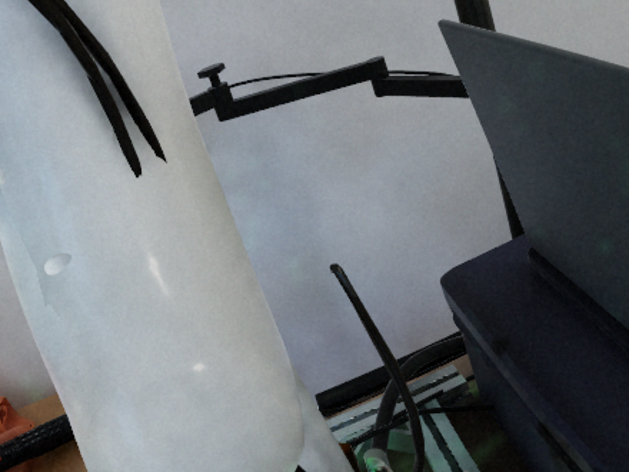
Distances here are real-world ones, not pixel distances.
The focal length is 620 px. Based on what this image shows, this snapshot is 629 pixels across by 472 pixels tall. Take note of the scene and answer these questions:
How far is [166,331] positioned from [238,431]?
1.77 inches

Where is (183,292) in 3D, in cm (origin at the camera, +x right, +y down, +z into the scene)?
(-5.1, 2.2, 23.6)

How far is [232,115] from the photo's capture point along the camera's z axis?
802 mm

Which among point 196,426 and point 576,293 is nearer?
point 196,426

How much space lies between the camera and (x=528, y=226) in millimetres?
542

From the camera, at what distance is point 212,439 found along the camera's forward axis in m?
0.217

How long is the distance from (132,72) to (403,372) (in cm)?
53.3

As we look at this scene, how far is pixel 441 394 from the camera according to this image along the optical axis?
0.672 metres

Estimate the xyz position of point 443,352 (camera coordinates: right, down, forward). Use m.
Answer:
(0.152, 0.141, 0.721)

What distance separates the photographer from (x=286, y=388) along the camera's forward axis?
241 mm

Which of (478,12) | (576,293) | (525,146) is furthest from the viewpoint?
(478,12)

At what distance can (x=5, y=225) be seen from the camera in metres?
0.247

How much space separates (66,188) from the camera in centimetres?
23.1

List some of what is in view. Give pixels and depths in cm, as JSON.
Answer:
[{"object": "black remote", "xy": [57, 431], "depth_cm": 82.3}]

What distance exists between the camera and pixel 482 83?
44.6 centimetres

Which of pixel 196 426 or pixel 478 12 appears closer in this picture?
pixel 196 426

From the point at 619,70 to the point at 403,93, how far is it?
483mm

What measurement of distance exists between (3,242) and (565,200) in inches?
14.06
